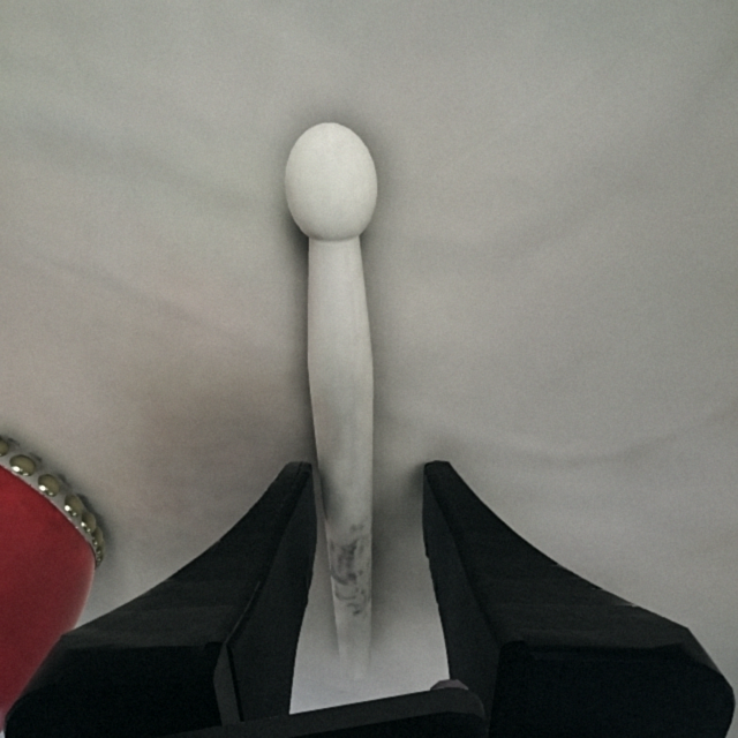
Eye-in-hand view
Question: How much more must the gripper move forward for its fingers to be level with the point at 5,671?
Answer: 0.6 cm

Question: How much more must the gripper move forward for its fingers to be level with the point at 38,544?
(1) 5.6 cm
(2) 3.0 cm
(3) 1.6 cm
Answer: 2

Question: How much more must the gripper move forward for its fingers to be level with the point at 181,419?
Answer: 2.2 cm

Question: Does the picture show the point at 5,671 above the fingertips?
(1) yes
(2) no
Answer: 2

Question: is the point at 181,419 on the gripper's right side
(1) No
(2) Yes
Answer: 1

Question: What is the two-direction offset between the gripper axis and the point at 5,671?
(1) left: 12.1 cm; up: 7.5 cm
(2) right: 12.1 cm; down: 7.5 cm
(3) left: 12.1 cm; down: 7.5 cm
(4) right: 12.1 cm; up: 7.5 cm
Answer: 3

